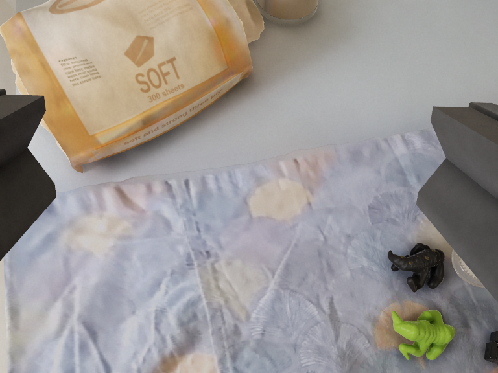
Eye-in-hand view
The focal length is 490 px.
In this image, the black dinosaur toy located at [425, 261] sits on the gripper's right.
In this image, the lime green animal toy located at [439, 337] sits on the gripper's right.
In this image, point [72, 34] sits on the gripper's left.
